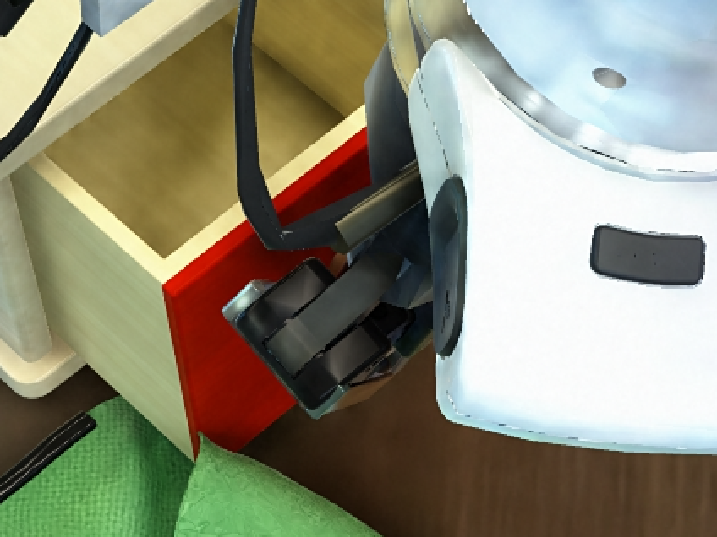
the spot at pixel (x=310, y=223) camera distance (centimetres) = 50.8
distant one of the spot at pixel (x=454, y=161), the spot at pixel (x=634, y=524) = spot at pixel (x=634, y=524)
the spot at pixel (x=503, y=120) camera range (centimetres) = 47.3
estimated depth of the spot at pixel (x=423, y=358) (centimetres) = 74.4
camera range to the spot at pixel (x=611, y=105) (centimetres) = 45.6
